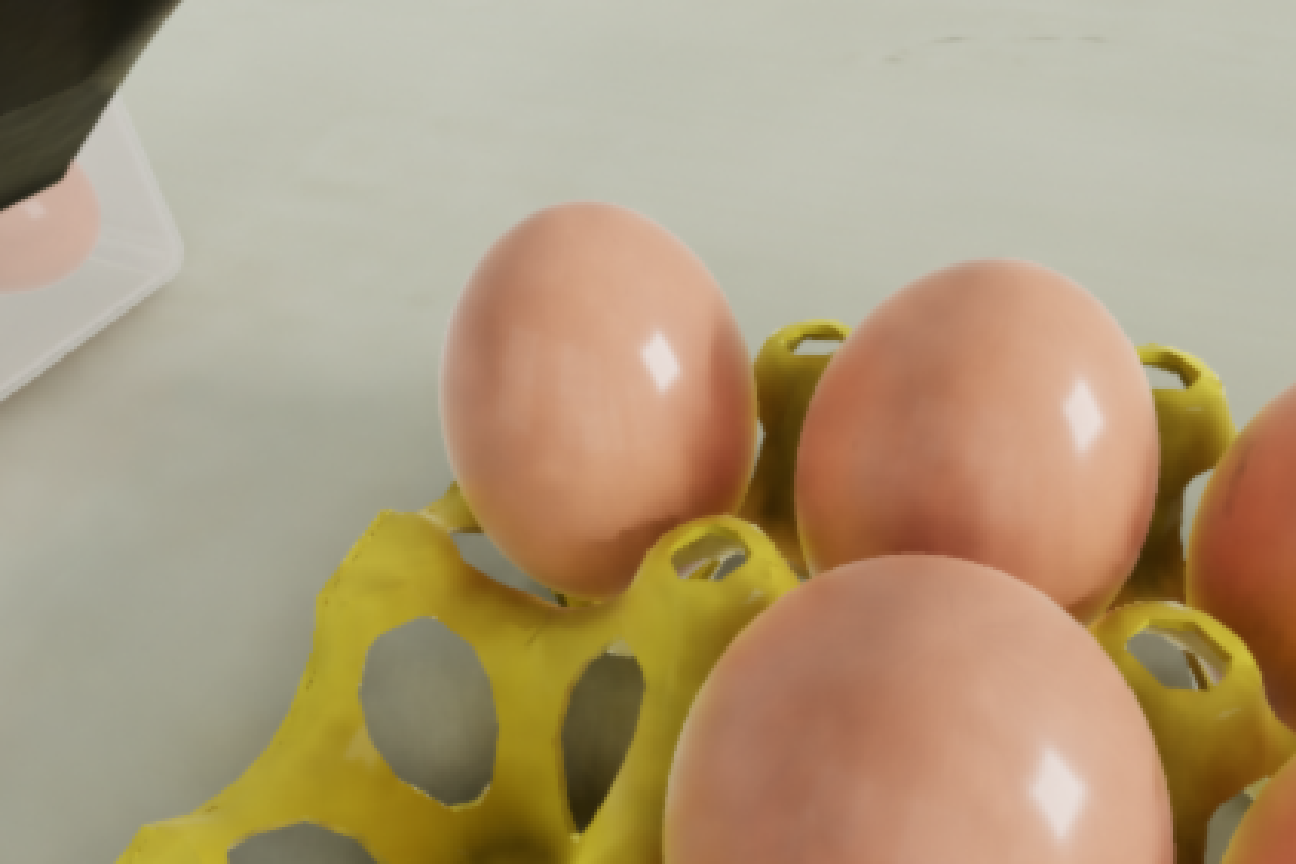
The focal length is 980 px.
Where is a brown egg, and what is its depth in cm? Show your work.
Location: (648, 344)
Opposite edges: (456, 484), (726, 299)
Span in pixels = sqrt((726 - 456)^2 + (484 - 299)^2) = 327 px
True span ≈ 4.0 cm
Distance from the camera = focal length * true span / span in pixels = 980 * 4.0 / 327 = 12.0 cm
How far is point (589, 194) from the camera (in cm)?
27.3
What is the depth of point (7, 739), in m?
0.15
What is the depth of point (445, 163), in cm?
29.1
